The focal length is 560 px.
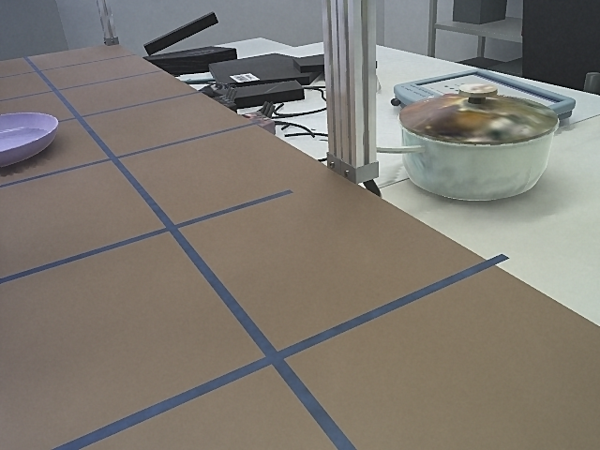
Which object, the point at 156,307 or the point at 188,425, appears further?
the point at 156,307

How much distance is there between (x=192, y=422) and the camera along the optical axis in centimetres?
36.4

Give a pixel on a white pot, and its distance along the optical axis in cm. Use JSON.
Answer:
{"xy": [425, 155], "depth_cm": 74.2}

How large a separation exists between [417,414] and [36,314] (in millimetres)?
331

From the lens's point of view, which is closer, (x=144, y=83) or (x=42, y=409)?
(x=42, y=409)

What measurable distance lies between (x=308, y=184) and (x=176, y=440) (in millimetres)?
384

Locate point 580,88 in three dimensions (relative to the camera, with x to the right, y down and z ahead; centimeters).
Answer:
(67.3, -32.7, 133.2)

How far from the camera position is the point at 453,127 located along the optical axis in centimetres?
72.1

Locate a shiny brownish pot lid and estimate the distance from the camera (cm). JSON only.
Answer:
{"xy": [450, 116], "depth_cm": 74.1}

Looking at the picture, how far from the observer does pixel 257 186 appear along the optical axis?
68.2 centimetres

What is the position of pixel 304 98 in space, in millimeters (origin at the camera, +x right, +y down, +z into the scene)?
(9, -279, 1231)

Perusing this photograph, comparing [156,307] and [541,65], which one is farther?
[541,65]

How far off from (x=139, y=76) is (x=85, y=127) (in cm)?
34.6

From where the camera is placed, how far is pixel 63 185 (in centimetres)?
72.6

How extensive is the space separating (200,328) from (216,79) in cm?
105.6

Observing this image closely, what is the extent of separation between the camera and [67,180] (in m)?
0.739

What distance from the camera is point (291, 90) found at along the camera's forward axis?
1214 mm

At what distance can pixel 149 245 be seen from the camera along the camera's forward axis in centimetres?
57.2

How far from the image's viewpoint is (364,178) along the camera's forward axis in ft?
2.190
